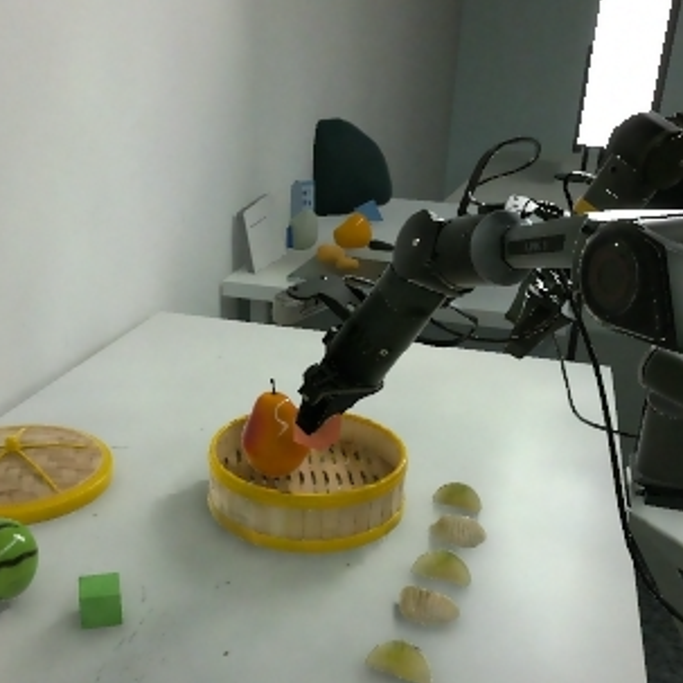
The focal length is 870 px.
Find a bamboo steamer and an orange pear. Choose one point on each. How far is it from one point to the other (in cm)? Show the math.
Bamboo steamer: pixel (305, 512), depth ~ 86.0 cm
Orange pear: pixel (264, 445), depth ~ 93.8 cm
Offset across the image ~ 7.8 cm
Depth offset = 93.8 - 86.0 = 7.8 cm
Total distance = sqrt(offset across the image**2 + depth offset**2) = sqrt(7.8**2 + 7.8**2) = 11.0 cm
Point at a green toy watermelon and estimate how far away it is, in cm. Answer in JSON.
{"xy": [1, 571], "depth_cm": 74.9}
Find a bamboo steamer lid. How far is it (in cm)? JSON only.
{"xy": [28, 494], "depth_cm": 92.2}
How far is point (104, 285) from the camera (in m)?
1.380
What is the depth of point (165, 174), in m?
1.537
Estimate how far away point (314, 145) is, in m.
2.425
